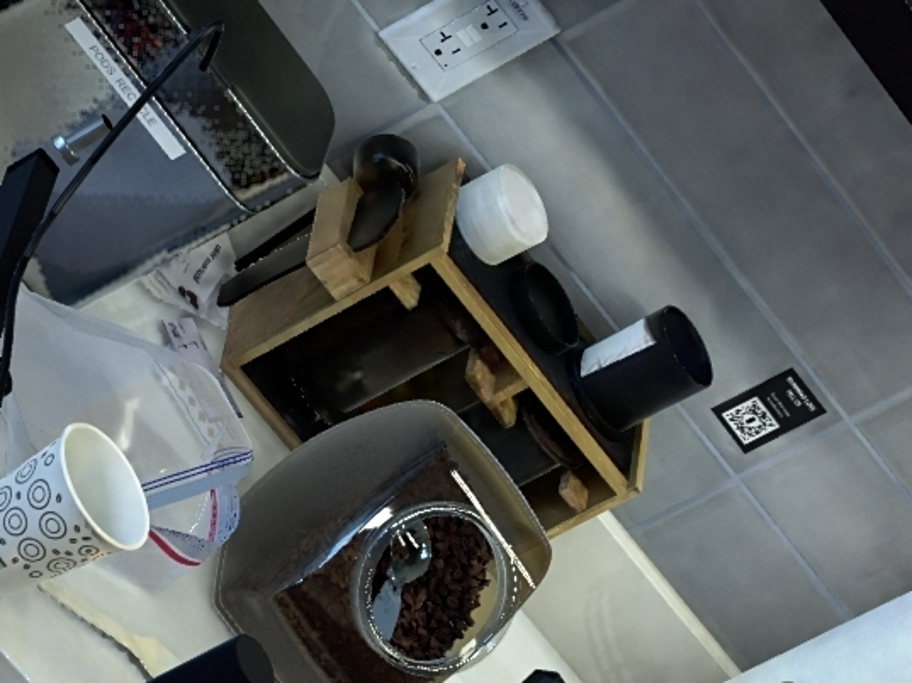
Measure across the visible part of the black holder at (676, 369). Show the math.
Physical size ≈ 6.8 cm
Opposite edges: (619, 329), (660, 411)
Apparent size = √((660 - 619)² + (411 - 329)²) = 92 px
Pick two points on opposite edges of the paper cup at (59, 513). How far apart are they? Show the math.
Physical size ≈ 7.6 cm
Opposite edges: (38, 453), (79, 567)
Apparent size = √((79 - 38)² + (567 - 453)²) = 121 px
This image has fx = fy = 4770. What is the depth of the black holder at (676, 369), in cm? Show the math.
Depth = focal length × physical size / apparent size = 4770 × 6.8 / 92 = 352.6 cm
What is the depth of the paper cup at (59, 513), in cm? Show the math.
Depth = focal length × physical size / apparent size = 4770 × 7.6 / 121 = 299.6 cm
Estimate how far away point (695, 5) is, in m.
3.433
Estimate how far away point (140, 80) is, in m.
3.168
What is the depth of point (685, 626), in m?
3.738
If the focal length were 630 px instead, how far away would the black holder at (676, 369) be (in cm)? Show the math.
Depth = focal length × physical size / apparent size = 630 × 6.8 / 92 = 46.6 cm
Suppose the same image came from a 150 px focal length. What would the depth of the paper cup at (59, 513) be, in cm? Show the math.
Depth = focal length × physical size / apparent size = 150 × 7.6 / 121 = 9.4 cm
